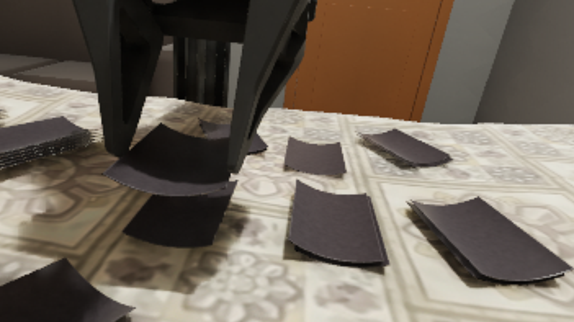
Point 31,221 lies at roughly 20 centimetres from the camera.
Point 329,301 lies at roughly 17 centimetres from the camera.
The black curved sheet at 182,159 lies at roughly 19 centimetres from the camera.
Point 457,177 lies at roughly 34 centimetres from the camera.
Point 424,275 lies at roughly 20 centimetres from the camera.
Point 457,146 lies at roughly 41 centimetres from the camera.
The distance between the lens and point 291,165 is 31 centimetres.
